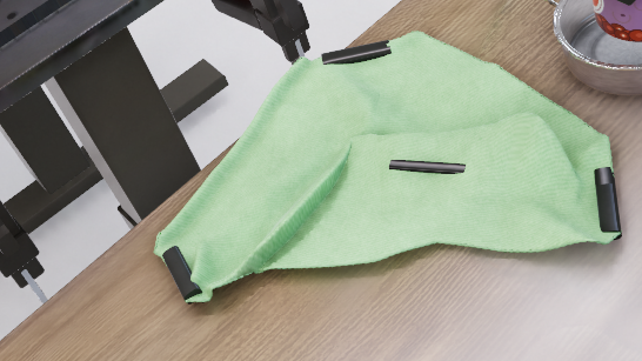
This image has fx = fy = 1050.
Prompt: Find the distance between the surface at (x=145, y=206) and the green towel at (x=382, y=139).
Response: 36.5 centimeters

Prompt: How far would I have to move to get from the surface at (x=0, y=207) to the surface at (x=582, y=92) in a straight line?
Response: 40.6 centimeters

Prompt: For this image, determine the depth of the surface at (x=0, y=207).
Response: 74.8 centimeters

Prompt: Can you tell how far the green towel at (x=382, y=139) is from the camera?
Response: 67.3 centimeters

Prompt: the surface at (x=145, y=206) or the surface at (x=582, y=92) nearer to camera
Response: The surface at (x=582, y=92)

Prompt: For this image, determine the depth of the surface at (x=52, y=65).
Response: 73.6 centimeters

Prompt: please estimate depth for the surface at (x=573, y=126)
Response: 65.2 centimeters

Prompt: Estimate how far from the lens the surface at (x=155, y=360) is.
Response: 62.7 centimeters

